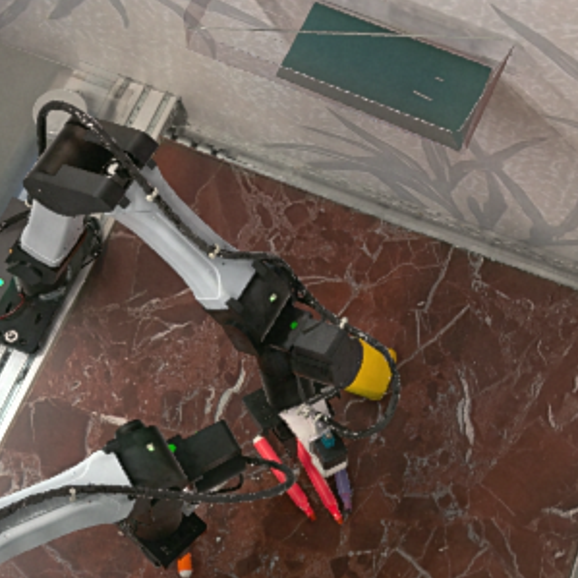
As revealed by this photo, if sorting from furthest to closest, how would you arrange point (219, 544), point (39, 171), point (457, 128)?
point (219, 544)
point (457, 128)
point (39, 171)

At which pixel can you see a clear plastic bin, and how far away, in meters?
(248, 39), 1.780 meters

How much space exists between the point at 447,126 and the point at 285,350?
12.44 inches

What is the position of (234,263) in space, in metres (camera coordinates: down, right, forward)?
(-0.027, -0.058, 1.664)

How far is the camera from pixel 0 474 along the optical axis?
1898mm

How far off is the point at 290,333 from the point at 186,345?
0.294m

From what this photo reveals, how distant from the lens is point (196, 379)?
1.955 m

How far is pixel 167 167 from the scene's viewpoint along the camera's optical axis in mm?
2083

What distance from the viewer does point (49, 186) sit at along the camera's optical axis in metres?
1.602

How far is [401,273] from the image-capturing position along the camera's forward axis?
2023mm

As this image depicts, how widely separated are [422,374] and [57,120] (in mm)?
572

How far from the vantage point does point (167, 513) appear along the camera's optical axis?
1604mm

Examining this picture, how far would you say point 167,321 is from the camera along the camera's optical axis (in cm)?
198.7

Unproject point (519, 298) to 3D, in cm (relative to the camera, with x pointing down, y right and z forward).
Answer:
(1.3, 30.2, 201.2)

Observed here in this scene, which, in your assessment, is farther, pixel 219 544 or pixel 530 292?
pixel 530 292

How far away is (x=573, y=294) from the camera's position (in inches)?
79.38

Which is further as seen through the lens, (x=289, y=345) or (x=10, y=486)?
(x=10, y=486)

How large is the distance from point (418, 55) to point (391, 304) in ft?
1.212
